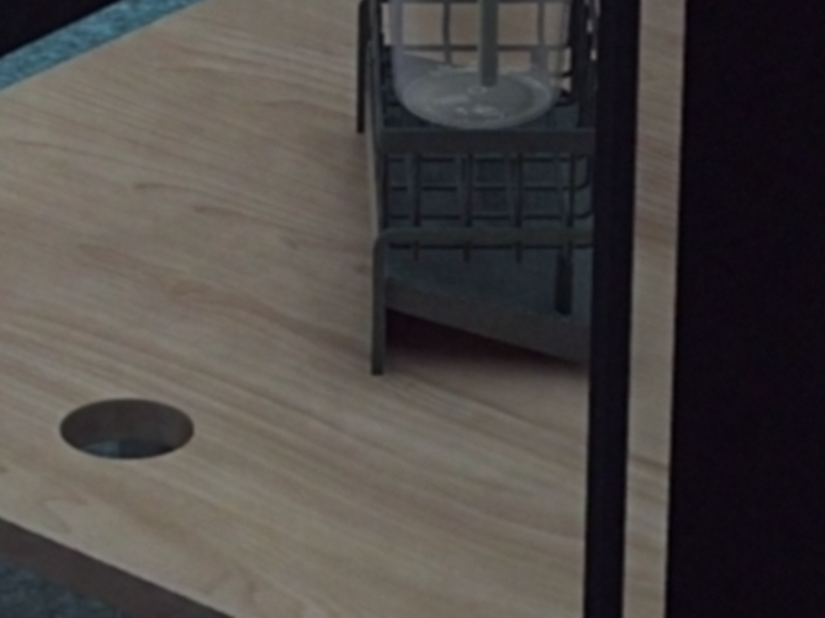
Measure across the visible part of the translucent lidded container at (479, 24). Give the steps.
Actual size ≈ 7.0 cm
Opposite edges: (390, 23), (568, 26)
Size in pixels = √((568 - 390)² + (26 - 23)²) = 178 px
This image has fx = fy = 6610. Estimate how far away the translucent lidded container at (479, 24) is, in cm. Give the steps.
Distance from the camera = focal length × actual size / size in pixels = 6610 × 7.0 / 178 = 259.9 cm
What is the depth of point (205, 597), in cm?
237.5
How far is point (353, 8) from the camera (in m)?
2.860
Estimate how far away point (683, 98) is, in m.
1.200
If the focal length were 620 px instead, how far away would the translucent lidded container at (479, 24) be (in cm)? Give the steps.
Distance from the camera = focal length × actual size / size in pixels = 620 × 7.0 / 178 = 24.4 cm
